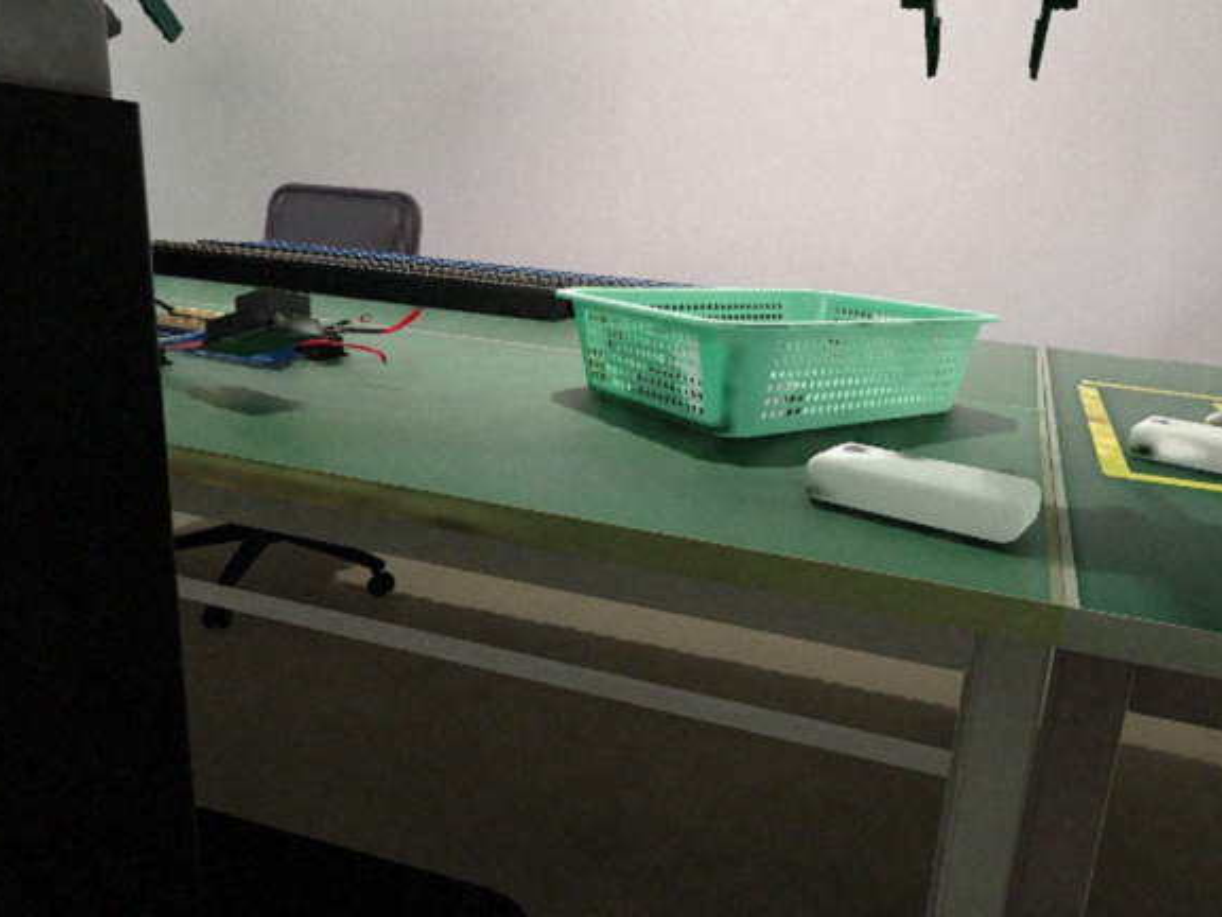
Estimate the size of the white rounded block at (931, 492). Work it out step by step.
Real span ≈ 15.6 cm
Edges: (806, 466), (1036, 515)
Apparent span = √((1036 − 806)² + (515 − 466)²) = 235 px
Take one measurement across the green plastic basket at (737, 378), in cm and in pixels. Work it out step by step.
Real span ≈ 39.5 cm
Edges: (583, 362), (966, 362)
Apparent span = 966 − 583 = 383 px
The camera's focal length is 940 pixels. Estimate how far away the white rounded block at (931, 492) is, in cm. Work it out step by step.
Depth = focal length × real span / apparent span = 940 × 15.6 / 235 = 62.4 cm
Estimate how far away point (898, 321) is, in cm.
87.0
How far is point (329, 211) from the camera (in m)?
2.380
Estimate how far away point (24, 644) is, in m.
0.465
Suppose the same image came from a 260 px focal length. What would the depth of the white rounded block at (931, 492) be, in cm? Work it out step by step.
Depth = focal length × real span / apparent span = 260 × 15.6 / 235 = 17.3 cm
